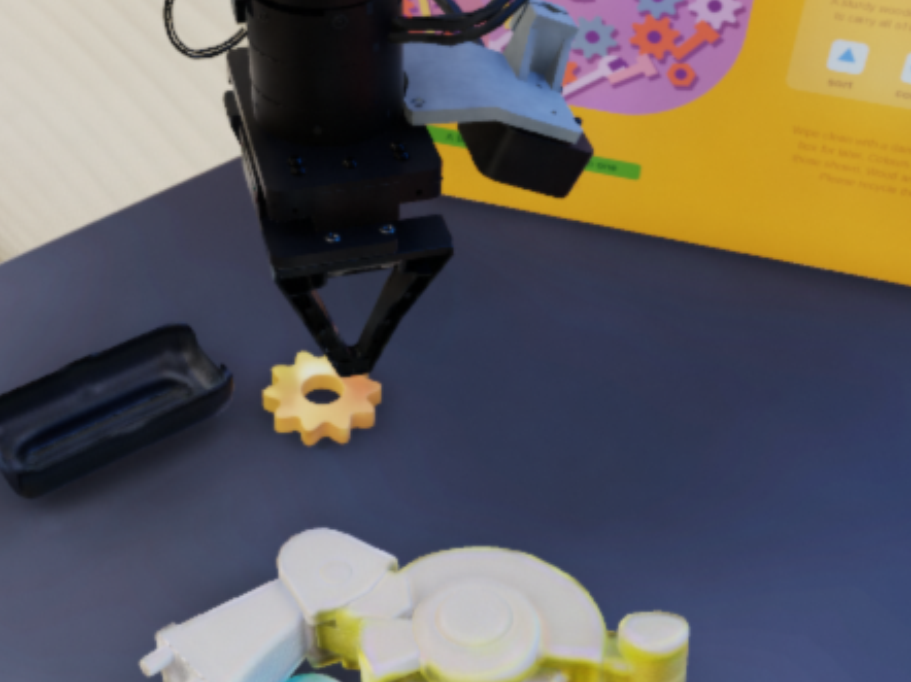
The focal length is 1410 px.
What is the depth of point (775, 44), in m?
0.670
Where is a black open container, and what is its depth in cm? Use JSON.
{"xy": [147, 394], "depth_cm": 65.6}
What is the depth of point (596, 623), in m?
0.519
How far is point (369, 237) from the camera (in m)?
0.505
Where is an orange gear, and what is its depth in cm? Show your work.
Location: (316, 427)
Opposite edges: (272, 381), (372, 424)
Apparent span = √((372 − 272)² + (424 − 381)²) = 109 px
True span ≈ 5.3 cm
Distance from the camera = focal length × true span / apparent span = 1410 × 5.3 / 109 = 68.6 cm
